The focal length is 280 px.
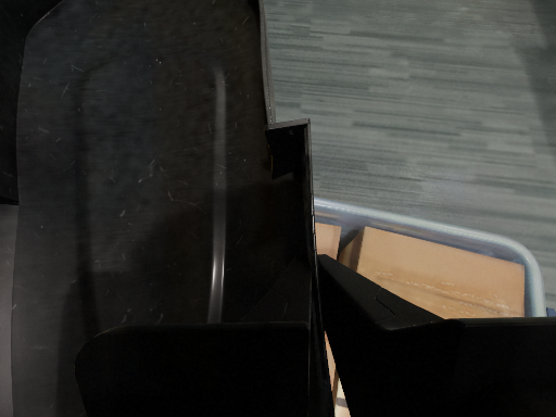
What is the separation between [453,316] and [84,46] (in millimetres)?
519

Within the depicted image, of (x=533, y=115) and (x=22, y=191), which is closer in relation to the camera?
(x=22, y=191)

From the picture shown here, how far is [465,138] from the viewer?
46.07 inches

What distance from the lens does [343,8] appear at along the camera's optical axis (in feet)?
4.80

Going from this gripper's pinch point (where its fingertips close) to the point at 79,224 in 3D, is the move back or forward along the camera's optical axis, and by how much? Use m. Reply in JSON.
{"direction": "forward", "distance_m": 0.020}

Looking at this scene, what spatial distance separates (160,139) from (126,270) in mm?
65

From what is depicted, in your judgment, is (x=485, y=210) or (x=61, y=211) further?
(x=485, y=210)

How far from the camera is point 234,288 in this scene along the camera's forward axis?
121mm

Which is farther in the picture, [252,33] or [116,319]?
[252,33]

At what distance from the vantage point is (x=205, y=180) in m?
0.13

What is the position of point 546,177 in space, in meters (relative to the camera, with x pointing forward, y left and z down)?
(1.103, -1.072, -0.123)

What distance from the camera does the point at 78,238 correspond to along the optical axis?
0.417 feet

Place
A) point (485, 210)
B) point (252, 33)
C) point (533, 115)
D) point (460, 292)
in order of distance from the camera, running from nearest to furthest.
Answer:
point (252, 33) < point (460, 292) < point (485, 210) < point (533, 115)

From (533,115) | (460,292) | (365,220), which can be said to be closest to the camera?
(460,292)

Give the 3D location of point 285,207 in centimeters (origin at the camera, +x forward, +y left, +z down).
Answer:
(12.0, -0.3, 0.0)

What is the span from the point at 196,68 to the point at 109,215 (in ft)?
0.28

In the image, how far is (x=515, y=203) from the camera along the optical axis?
106.4 centimetres

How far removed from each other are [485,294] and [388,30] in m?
1.44

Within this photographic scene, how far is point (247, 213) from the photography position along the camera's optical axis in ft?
0.41

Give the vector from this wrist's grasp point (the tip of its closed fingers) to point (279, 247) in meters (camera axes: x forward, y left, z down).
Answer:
(0.011, 0.011, -0.007)

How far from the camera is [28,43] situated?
142 millimetres

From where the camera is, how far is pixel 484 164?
112.5 cm

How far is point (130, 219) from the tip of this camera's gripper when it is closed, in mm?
86

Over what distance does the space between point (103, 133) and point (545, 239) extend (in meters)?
1.39

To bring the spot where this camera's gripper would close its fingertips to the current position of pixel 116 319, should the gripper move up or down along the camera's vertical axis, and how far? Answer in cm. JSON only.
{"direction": "down", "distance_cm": 2.5}

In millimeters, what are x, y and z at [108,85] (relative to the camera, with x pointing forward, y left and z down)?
(143, 88, -64)

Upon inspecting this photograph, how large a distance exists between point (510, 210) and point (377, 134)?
579mm
